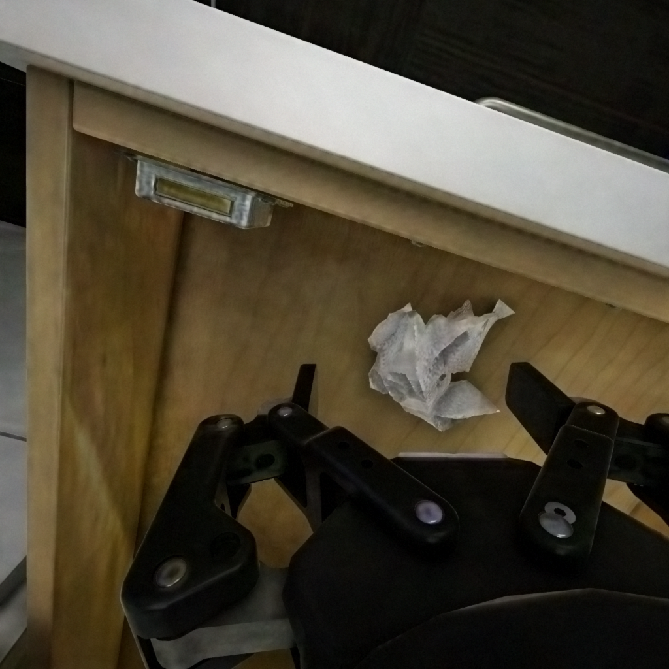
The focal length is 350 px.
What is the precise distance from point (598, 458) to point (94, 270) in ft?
0.542

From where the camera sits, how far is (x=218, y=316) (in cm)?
20.5

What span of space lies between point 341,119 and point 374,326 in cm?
13.7

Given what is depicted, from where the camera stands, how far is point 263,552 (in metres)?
0.270

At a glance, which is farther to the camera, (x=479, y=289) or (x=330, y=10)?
(x=330, y=10)

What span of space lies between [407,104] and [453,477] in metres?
0.088

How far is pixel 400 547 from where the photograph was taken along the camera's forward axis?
70mm

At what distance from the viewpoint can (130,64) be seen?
0.244 ft

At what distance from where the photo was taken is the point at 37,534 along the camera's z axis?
0.154 metres

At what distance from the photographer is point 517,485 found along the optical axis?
85 mm

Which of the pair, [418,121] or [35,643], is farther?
[35,643]

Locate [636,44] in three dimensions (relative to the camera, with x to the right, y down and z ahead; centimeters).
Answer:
(61.6, -59.1, 71.5)

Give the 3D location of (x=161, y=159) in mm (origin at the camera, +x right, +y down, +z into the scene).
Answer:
(-74, -75, 150)

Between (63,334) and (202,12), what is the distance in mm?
106

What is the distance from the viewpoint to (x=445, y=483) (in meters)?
0.086

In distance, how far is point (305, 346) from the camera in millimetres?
210

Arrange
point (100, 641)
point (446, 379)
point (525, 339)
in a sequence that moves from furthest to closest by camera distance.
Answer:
point (100, 641), point (525, 339), point (446, 379)

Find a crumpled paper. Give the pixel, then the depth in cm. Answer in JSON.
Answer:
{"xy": [423, 351], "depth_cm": 14.9}
